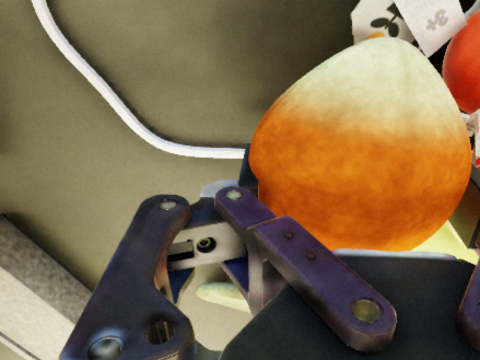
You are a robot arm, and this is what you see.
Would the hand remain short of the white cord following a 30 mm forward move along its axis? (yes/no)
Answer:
no
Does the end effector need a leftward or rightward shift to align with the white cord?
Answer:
left
